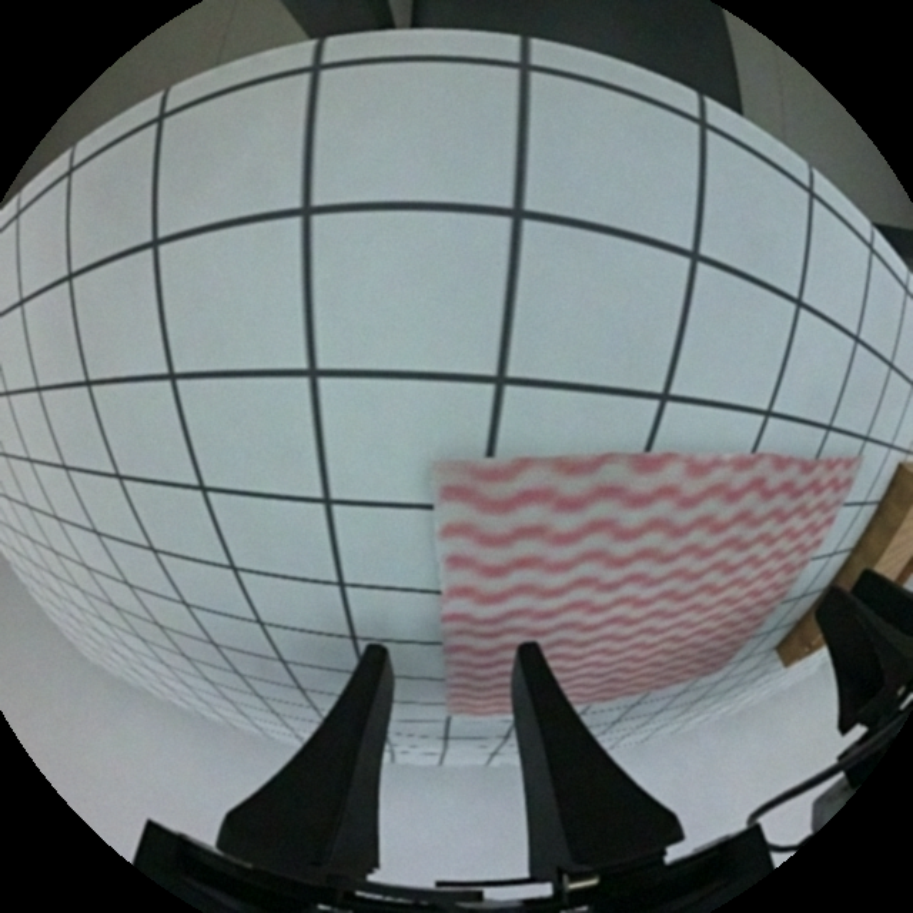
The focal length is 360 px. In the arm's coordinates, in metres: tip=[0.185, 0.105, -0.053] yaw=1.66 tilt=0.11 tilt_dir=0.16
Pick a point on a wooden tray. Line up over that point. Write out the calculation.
Wooden tray: pixel (838, 578)
Where the gripper would land: (452, 603)
Error right in the picture ≈ 0.280 m
Error up in the picture ≈ -0.043 m (measured in the arm's xy plane; from this camera angle, the point appears above the landing spot)
Picture right, in the arm's axes = (cos(yaw), sin(yaw)) = (cos(1.66), sin(1.66)) = (-0.089, 0.996)
Picture up, in the arm's axes = (-sin(yaw), cos(yaw)) = (-0.996, -0.089)
Move = error right × picture right + error up × picture up = 0.280 × (-0.089, 0.996) + (-0.043) × (-0.996, -0.089) = (0.018, 0.283) m
Target = tip + move = (0.185, 0.105) + (0.018, 0.283) = (0.203, 0.388) m
Length of the move = √(0.018² + 0.283²) = 0.284 m
Lined up already (within 0.02 m)? 0.284 ≥ 0.02, so no
